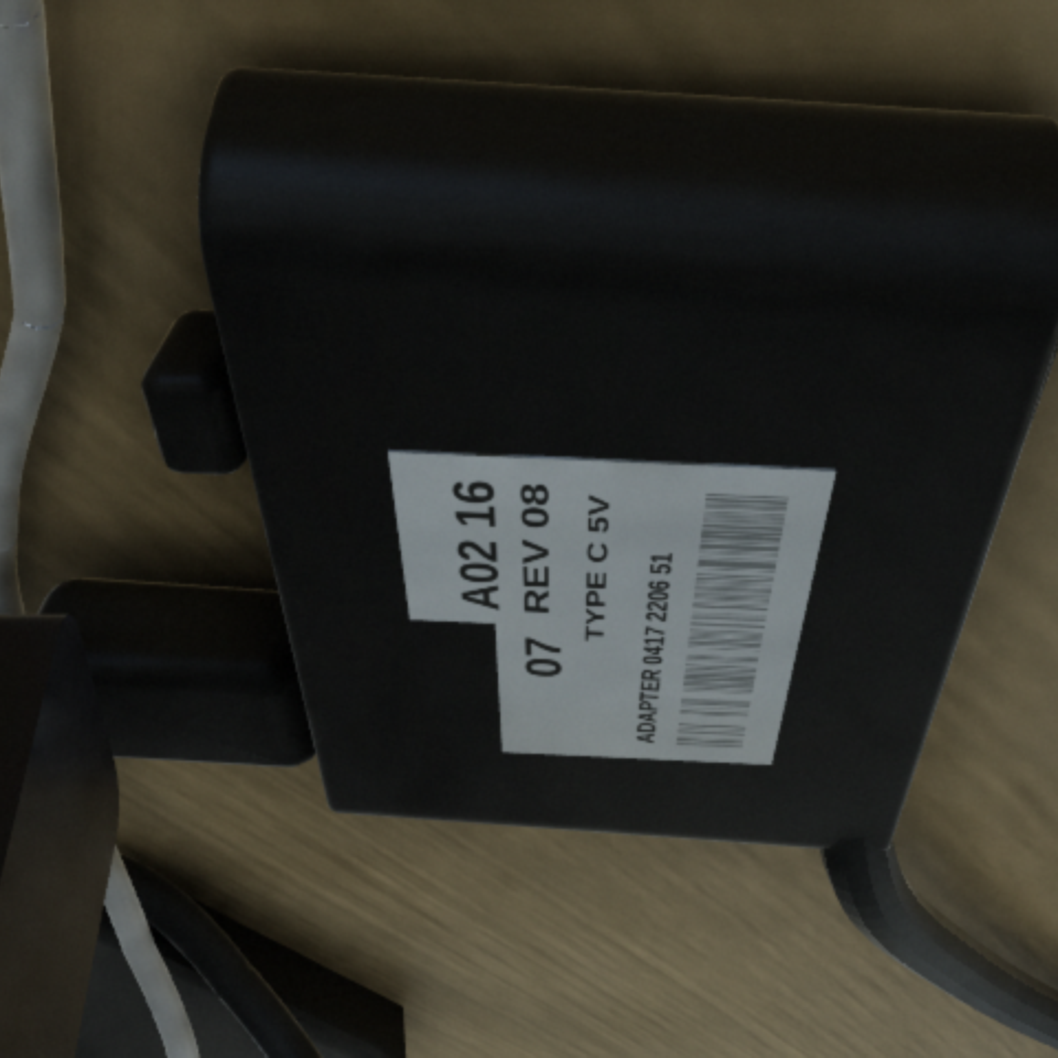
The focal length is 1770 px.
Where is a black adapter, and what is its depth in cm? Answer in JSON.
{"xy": [514, 311], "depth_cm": 11.0}
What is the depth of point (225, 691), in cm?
15.6
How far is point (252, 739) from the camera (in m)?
0.164
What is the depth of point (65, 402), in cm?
14.7
